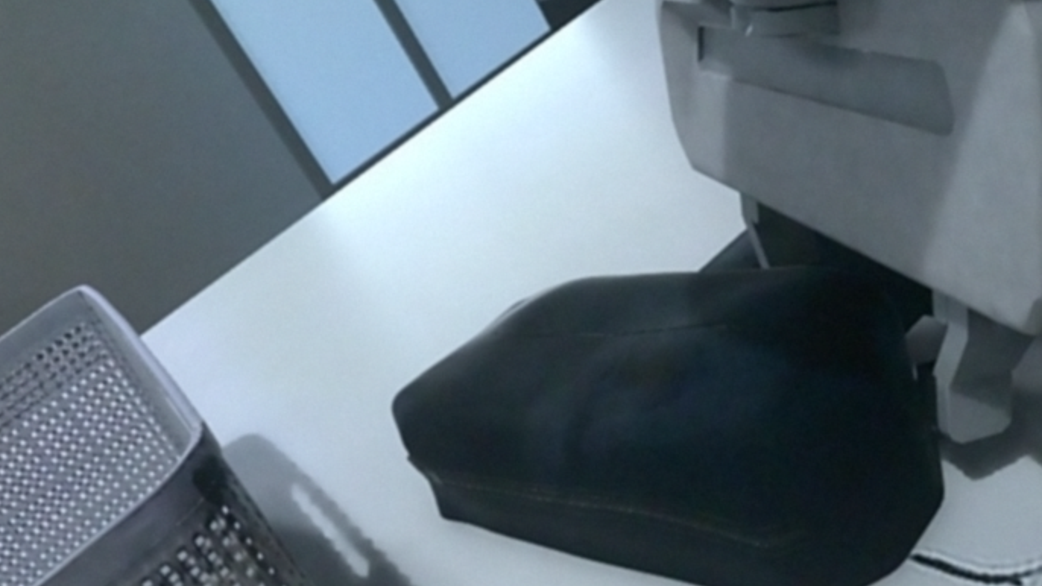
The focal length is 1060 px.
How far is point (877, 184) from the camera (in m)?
0.259
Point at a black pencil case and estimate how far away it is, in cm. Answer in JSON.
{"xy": [770, 403], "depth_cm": 26.7}
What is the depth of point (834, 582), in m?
0.274
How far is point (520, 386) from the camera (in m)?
0.357
